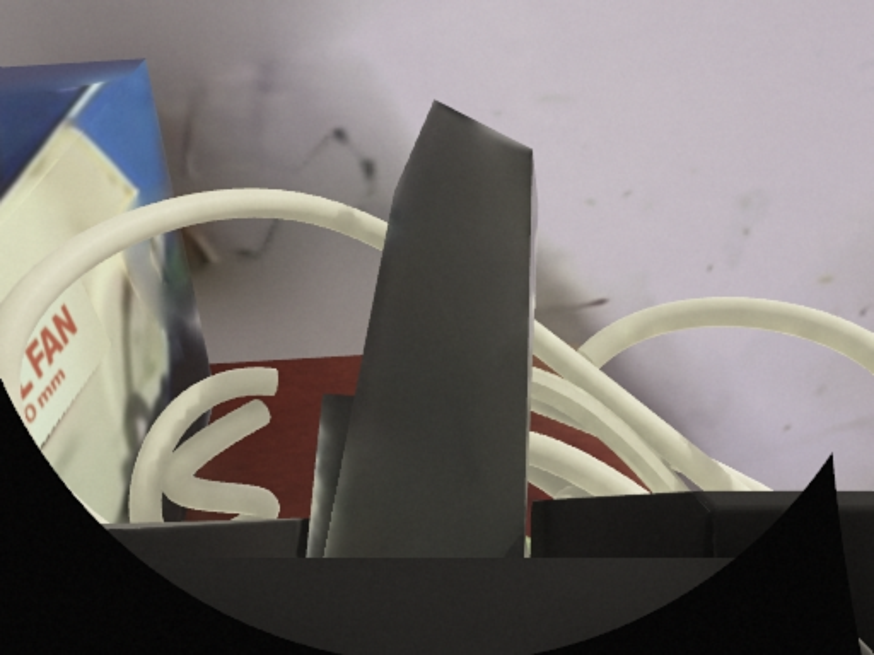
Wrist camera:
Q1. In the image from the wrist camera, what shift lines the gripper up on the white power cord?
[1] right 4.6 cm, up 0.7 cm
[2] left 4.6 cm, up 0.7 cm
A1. [1]

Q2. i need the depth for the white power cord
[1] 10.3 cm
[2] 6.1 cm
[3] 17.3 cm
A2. [3]

